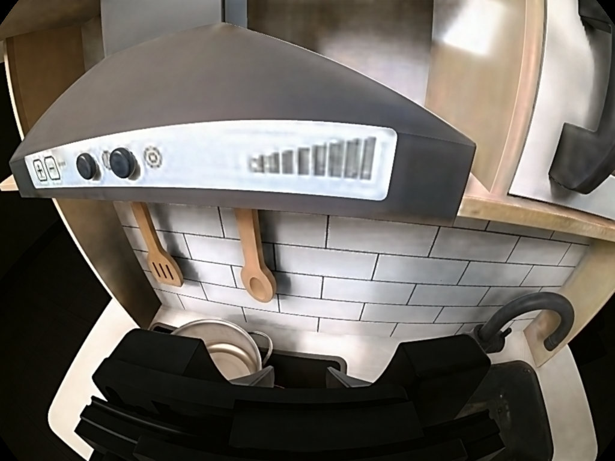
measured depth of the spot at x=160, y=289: 13 in
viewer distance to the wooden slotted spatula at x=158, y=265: 10 in
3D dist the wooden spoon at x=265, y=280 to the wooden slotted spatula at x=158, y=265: 5 in
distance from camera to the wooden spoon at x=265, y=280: 9 in
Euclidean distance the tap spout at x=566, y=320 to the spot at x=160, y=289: 21 in
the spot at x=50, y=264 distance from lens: 43 in
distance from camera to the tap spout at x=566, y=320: 7 in
